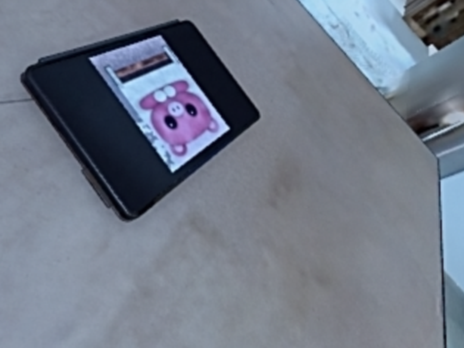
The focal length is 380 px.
* **range to the black tablet at x=190, y=103:** 44.0 centimeters
* **width of the black tablet at x=190, y=103:** 16.8 centimeters
